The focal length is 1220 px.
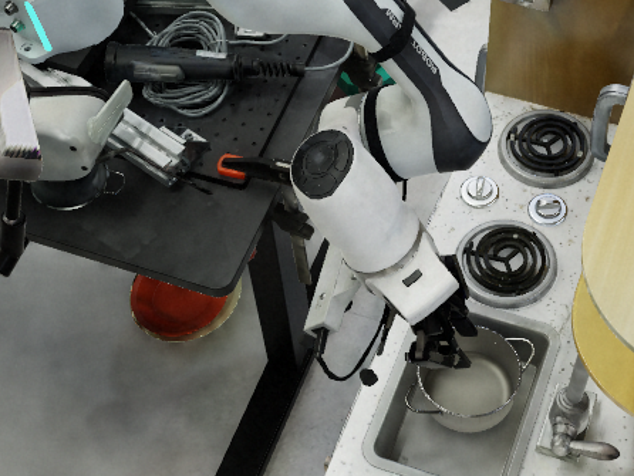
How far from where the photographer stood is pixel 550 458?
4.632ft

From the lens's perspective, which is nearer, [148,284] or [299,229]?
[299,229]

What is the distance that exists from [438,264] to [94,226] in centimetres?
47.8

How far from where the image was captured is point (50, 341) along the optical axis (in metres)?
2.23

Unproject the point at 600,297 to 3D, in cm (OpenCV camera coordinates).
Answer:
(24.6, 5.2, 104.3)

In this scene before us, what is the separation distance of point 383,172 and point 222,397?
3.423ft

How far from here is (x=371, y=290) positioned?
1240 millimetres

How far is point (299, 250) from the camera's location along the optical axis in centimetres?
159.4

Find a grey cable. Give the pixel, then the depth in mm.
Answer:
(189, 26), 1602 mm

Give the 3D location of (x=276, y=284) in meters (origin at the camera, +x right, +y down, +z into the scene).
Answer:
(-0.062, 0.072, 1.886)

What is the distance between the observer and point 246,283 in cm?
226.8

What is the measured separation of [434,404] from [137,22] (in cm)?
65.0

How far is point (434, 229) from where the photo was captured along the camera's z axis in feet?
5.29

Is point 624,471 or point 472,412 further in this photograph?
point 472,412

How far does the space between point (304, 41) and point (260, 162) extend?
235 mm

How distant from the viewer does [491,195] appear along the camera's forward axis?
1630mm

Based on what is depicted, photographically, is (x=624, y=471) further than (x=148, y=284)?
No

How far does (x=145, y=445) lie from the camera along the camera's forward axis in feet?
6.86
